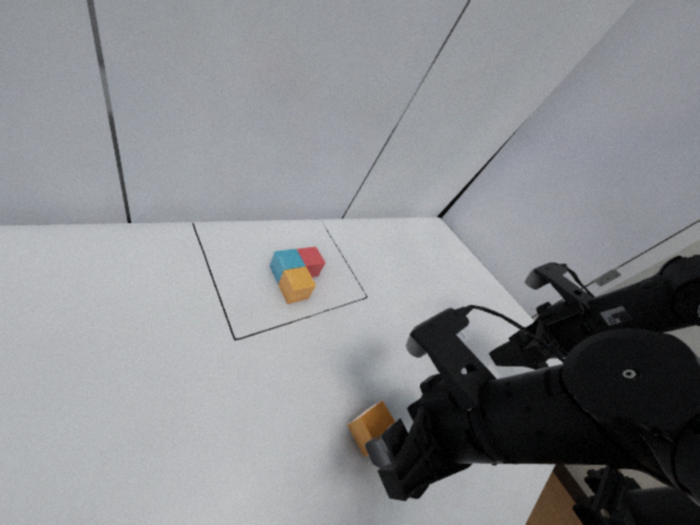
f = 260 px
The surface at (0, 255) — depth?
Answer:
30.0 centimetres
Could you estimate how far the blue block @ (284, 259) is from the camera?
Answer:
42.3 centimetres
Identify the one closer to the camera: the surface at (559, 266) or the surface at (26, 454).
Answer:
the surface at (26, 454)
